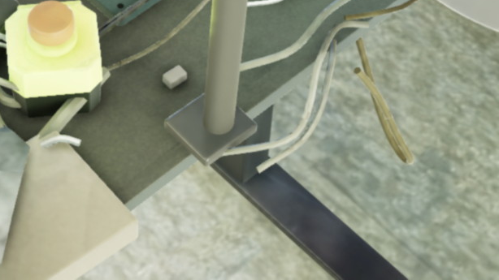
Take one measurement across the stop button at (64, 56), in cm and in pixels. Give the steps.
Physical span ≈ 7.7 cm
Opposite edges: (8, 62), (100, 53)
Apparent span = √((100 − 8)² + (62 − 53)²) = 92 px
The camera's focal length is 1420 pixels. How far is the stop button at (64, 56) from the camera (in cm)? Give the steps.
Distance from the camera = focal length × physical span ÷ apparent span = 1420 × 7.7 ÷ 92 = 118.8 cm
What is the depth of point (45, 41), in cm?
117.9
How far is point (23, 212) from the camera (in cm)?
115.1
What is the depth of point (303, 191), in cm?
203.1
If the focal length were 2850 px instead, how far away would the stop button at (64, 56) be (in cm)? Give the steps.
Distance from the camera = focal length × physical span ÷ apparent span = 2850 × 7.7 ÷ 92 = 238.5 cm
